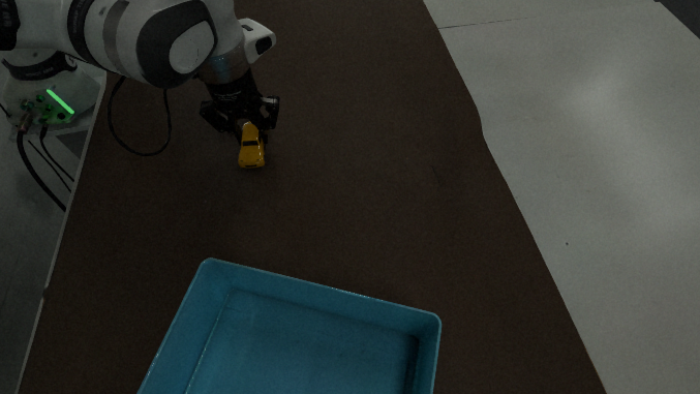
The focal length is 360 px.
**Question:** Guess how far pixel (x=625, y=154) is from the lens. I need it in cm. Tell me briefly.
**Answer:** The camera is separated from pixel (x=625, y=154) by 69.7 centimetres.

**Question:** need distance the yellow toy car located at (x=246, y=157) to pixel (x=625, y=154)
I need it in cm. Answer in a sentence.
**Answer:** In the real scene, the yellow toy car located at (x=246, y=157) and pixel (x=625, y=154) are separated by 71.3 centimetres, point to point.

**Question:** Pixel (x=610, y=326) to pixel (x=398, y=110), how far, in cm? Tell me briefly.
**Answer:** From pixel (x=610, y=326) to pixel (x=398, y=110) it is 51.7 centimetres.

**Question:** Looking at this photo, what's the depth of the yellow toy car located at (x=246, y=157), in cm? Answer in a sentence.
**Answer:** The distance between the lens and the yellow toy car located at (x=246, y=157) is 66.7 centimetres.

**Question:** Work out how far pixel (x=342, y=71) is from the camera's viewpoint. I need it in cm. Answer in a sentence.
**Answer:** From where the picture was taken, pixel (x=342, y=71) is about 83.3 centimetres away.

